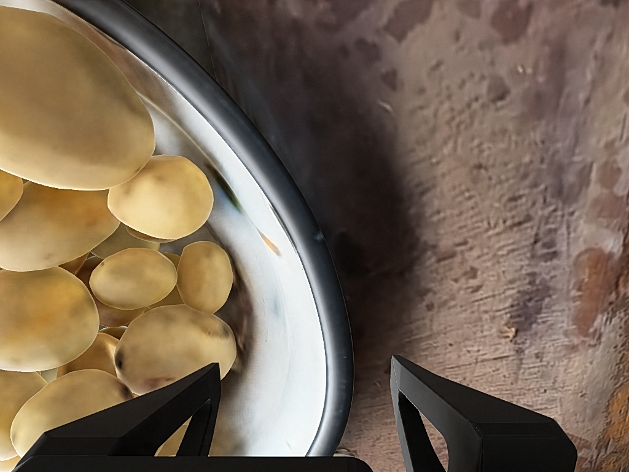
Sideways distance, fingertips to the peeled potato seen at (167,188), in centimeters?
Left 7.3cm

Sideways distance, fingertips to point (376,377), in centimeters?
Right 5.0cm

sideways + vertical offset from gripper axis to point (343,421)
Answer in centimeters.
Right 2.2cm, down 9.5cm

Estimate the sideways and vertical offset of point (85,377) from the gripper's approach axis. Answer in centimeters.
Left 13.1cm, down 5.3cm

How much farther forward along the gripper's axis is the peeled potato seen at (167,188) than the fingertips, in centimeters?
7.6cm

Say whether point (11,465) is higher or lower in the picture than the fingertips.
Lower

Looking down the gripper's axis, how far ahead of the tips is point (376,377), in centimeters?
13.3cm

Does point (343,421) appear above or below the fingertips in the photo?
Below

